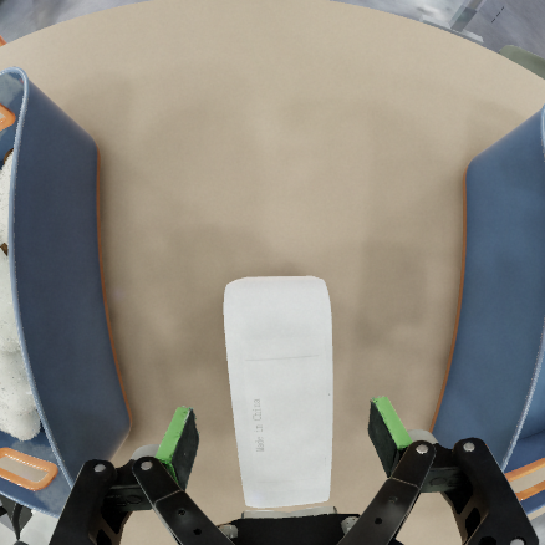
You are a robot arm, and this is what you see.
Guess how far the white rounded box at (x=280, y=407) is from the lens. In inches, please. A rough figure will do. Tell me briefly.
Its depth is about 5 inches.

From where this photo was taken, how far away is pixel (x=138, y=107)? In inches, please. A rough figure will do. Tell me briefly.
7 inches or so.

Find out if pixel (x=123, y=131) is farther than 20 inches from the camera
Nope

